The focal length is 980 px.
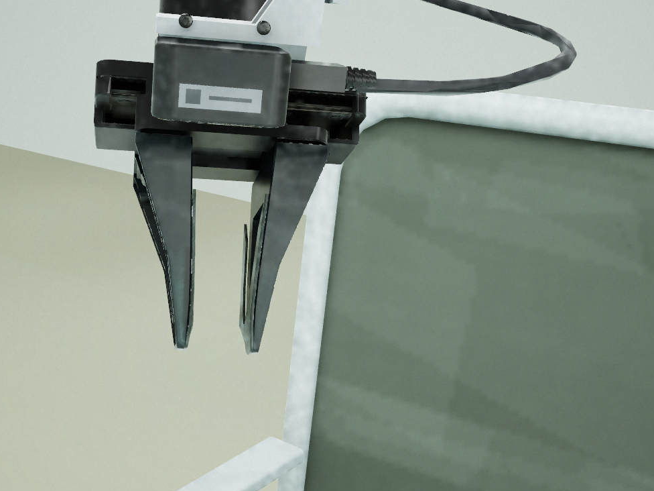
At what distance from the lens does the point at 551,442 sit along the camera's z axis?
0.978m

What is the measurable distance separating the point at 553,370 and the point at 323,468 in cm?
27.6

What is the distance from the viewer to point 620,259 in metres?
0.930

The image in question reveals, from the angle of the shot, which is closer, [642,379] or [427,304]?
[642,379]

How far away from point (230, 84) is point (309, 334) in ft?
2.487

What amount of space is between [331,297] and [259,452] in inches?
6.98

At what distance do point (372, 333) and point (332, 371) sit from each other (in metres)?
0.065

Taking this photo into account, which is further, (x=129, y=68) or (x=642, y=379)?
(x=642, y=379)

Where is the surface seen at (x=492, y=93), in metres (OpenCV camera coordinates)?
(0.159, -0.146, 0.949)

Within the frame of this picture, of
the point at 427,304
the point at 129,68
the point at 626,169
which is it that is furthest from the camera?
the point at 427,304

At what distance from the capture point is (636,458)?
0.951 m

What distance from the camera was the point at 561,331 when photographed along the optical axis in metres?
0.959

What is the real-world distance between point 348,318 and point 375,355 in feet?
0.160

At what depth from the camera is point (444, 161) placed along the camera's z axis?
974mm

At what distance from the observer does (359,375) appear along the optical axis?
1.039 meters

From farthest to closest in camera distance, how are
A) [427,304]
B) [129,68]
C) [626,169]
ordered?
[427,304]
[626,169]
[129,68]

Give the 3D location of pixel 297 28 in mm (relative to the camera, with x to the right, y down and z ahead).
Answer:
(-9, -67, 306)

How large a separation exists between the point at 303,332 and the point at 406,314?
4.45 inches

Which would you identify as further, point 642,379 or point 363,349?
point 363,349

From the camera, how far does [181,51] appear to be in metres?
0.291

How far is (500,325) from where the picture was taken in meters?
0.979

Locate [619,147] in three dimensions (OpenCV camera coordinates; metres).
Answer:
(0.271, -0.091, 0.916)

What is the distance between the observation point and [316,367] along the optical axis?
105.2cm
